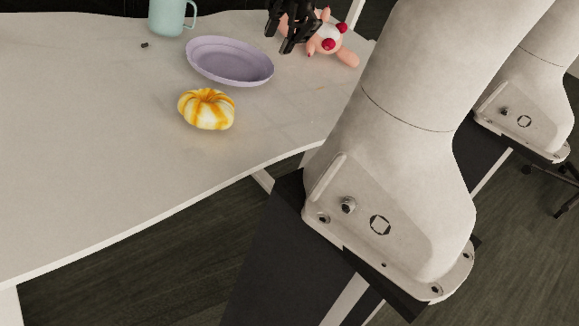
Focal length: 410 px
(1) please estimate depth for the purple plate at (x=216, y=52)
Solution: 0.917 m
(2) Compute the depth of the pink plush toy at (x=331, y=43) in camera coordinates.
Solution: 1.031 m
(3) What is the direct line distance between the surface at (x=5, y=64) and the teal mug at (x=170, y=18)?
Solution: 0.331 m
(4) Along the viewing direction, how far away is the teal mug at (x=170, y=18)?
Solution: 0.877 m
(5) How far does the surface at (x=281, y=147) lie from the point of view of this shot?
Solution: 0.733 m
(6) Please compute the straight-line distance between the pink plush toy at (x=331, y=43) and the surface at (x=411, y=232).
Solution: 0.736 m
